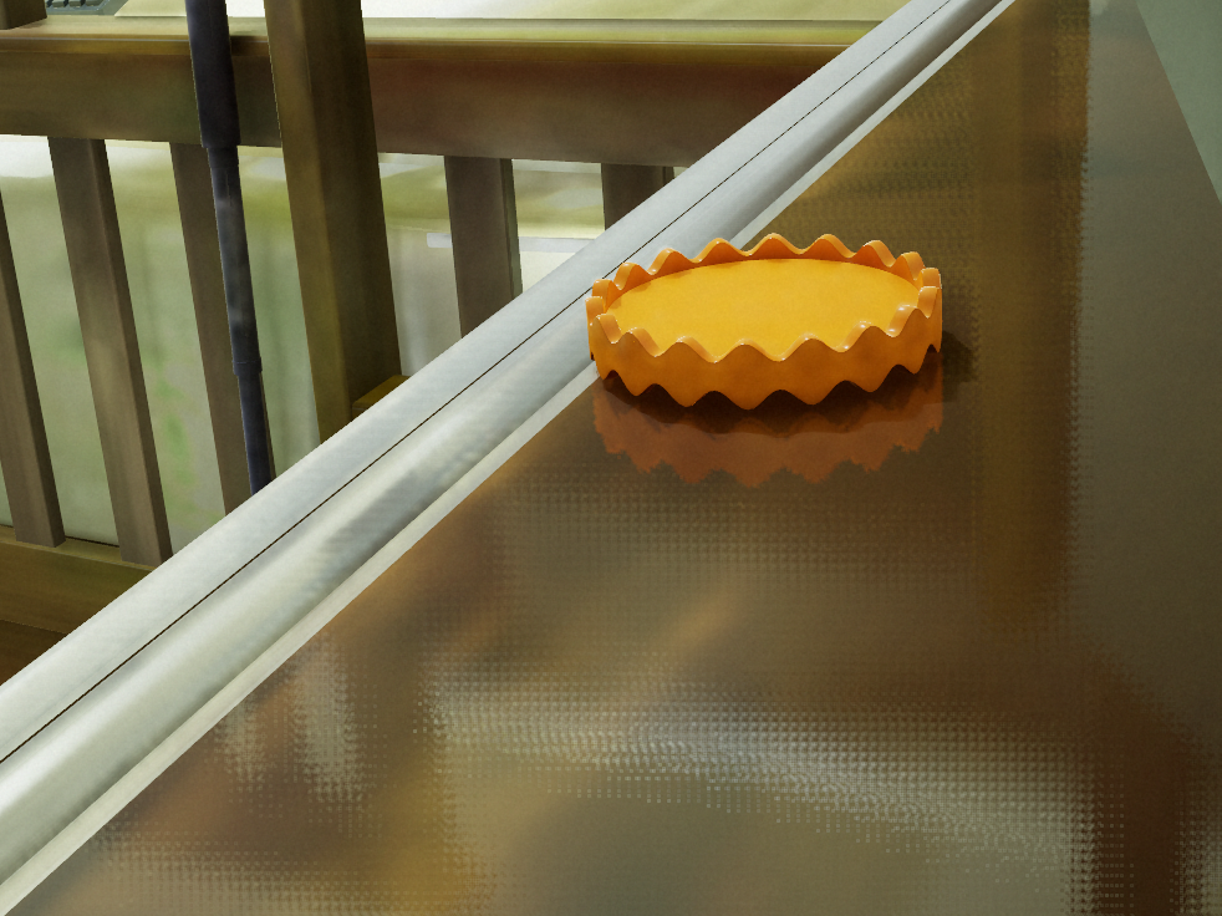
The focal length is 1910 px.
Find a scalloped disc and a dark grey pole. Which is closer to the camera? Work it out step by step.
Scalloped disc: at (708, 334), depth ≈ 17.1 cm
Dark grey pole: at (215, 95), depth ≈ 111.9 cm
Depths: 17.1 < 111.9
Closer to the camera: scalloped disc
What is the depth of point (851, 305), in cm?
17.3
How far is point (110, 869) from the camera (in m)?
0.110
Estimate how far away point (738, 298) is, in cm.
17.9
